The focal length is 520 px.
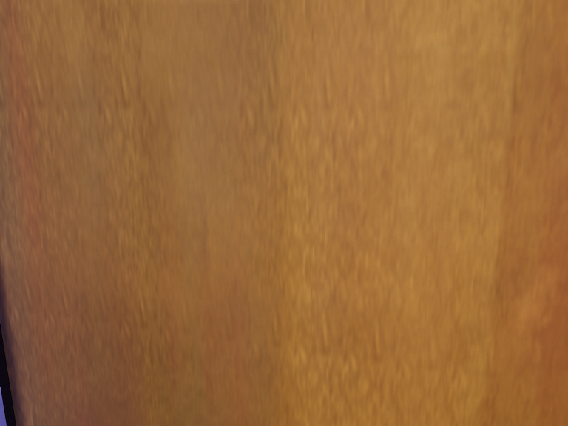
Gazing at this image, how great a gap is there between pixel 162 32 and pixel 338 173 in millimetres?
99

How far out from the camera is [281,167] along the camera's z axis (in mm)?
228

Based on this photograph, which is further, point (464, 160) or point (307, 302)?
point (307, 302)

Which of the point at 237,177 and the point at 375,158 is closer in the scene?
the point at 375,158

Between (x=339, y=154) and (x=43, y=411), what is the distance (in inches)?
9.26

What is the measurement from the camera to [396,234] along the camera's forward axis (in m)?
0.220

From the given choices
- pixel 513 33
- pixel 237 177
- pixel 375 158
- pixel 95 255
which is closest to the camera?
pixel 513 33

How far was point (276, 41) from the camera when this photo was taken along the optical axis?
0.216 meters

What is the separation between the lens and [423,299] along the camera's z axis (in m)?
0.224

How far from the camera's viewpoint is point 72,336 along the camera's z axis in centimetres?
28.7

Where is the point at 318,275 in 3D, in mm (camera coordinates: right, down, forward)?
(16, 28, 235)

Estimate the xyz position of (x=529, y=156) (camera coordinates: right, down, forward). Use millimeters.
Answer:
(93, -21, 198)

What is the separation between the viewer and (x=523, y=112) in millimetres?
195

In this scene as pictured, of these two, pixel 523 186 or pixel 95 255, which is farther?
pixel 95 255

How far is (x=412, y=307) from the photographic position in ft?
0.741

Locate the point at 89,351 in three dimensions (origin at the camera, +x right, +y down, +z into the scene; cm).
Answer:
(-10.6, 7.6, 28.6)

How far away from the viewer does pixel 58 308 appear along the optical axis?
0.936 ft

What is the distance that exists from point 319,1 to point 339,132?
52 mm

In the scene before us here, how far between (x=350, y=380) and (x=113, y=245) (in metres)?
0.135

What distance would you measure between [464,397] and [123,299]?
0.172 m

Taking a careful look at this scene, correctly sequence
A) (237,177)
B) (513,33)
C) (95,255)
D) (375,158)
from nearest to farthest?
1. (513,33)
2. (375,158)
3. (237,177)
4. (95,255)

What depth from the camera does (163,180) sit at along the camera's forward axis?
0.247 meters

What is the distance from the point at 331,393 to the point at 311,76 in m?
0.146
